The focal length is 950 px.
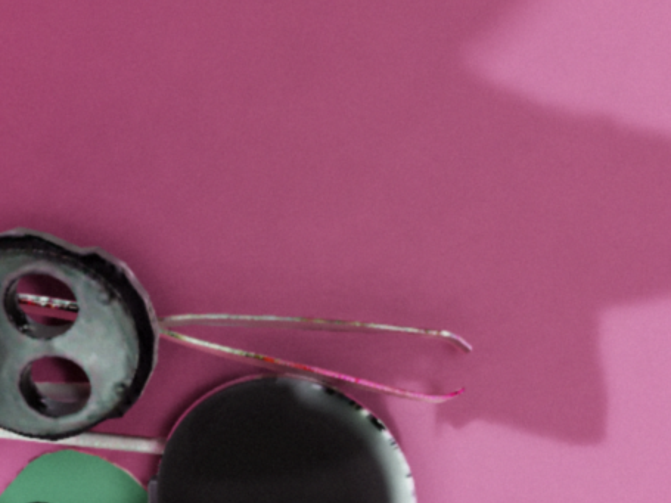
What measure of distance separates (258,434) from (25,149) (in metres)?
0.053

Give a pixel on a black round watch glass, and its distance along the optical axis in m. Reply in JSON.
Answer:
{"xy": [322, 488], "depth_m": 0.139}

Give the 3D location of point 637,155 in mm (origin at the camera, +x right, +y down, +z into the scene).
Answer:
(45, -14, 140)

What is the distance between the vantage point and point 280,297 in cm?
14.2

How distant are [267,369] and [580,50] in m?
0.066

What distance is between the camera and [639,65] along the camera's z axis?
13.8cm

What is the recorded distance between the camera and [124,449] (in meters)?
0.142

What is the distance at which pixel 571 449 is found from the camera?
5.77 inches

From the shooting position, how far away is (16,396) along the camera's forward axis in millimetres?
133

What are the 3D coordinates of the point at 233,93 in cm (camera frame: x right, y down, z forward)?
(-1.5, -2.3, 13.7)

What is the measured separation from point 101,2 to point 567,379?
0.289ft

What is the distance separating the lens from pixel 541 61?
13.7 centimetres

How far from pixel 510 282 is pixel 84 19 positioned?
72 mm

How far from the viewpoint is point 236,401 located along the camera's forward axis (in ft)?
0.451

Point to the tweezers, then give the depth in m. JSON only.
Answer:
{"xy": [283, 323], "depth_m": 0.139}

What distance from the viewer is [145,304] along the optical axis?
0.130 meters
